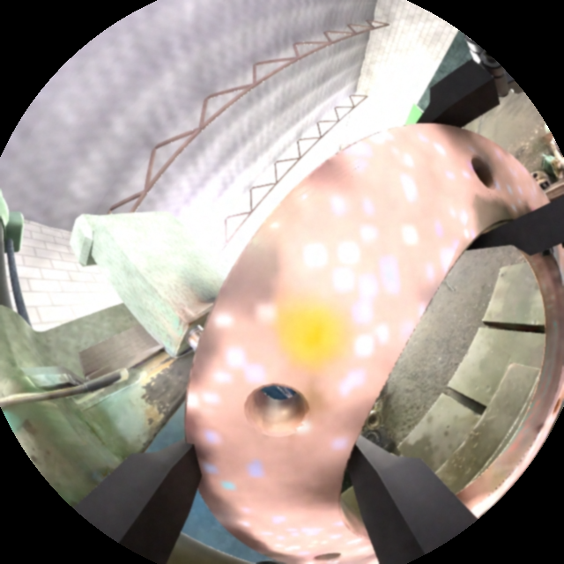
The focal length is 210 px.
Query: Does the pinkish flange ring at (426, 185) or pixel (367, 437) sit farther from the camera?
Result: pixel (367, 437)
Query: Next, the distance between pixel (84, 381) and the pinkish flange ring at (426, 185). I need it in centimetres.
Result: 68.1
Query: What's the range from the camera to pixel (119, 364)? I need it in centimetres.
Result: 44.0
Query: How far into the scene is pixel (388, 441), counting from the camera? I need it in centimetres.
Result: 105.9
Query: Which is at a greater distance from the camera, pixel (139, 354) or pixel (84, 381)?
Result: pixel (139, 354)
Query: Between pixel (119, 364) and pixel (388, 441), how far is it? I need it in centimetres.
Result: 160.9
